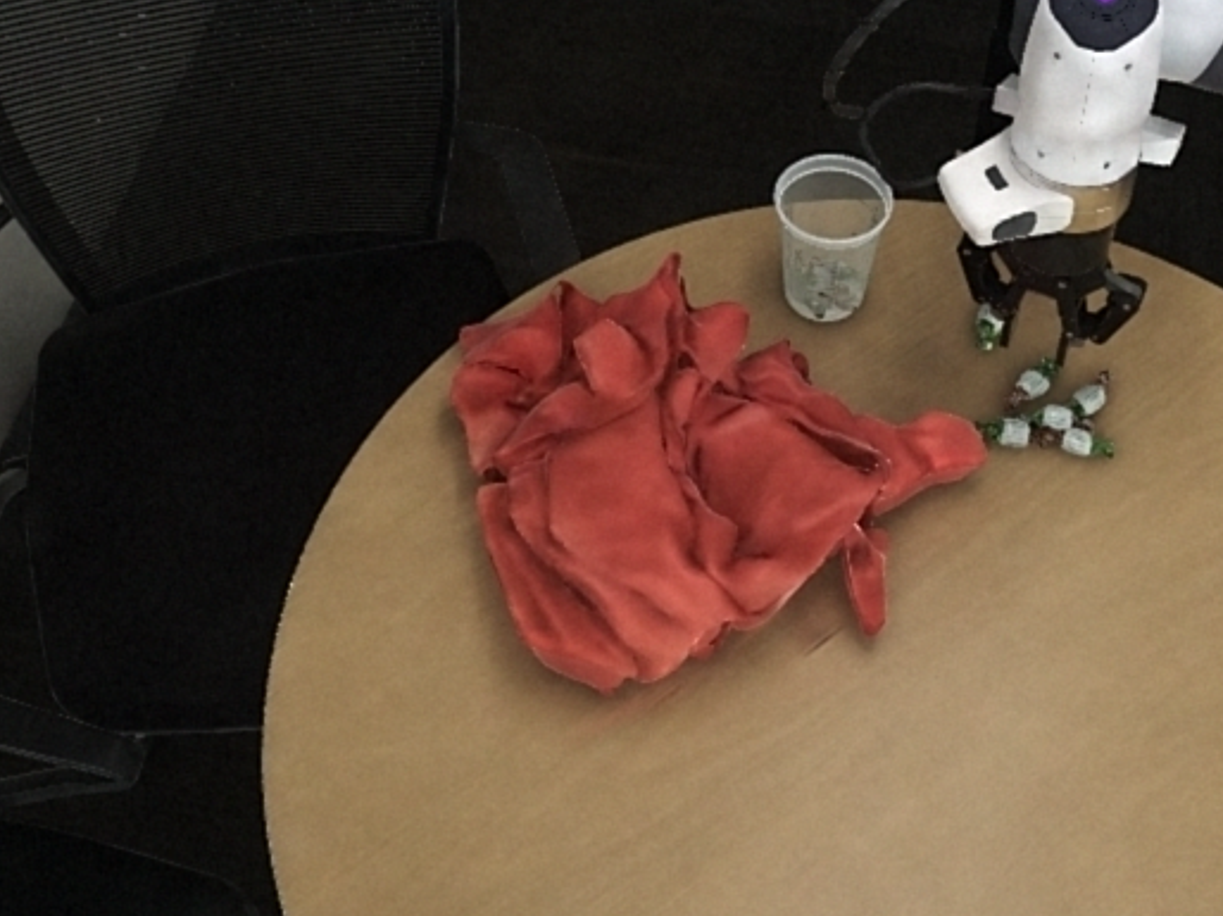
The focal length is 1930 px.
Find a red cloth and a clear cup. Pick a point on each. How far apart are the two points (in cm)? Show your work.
Red cloth: at (767, 481), depth ≈ 137.9 cm
Clear cup: at (841, 251), depth ≈ 149.0 cm
Offset across the image ≈ 17.4 cm
Depth offset = 149.0 - 137.9 = 11.1 cm
Total distance = √(offset across the image² + depth offset²) = √(17.4² + 11.1²) = 20.6 cm
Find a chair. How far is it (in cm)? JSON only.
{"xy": [139, 72], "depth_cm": 172.6}
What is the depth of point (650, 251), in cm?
162.1
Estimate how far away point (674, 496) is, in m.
1.350
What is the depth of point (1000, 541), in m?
1.434
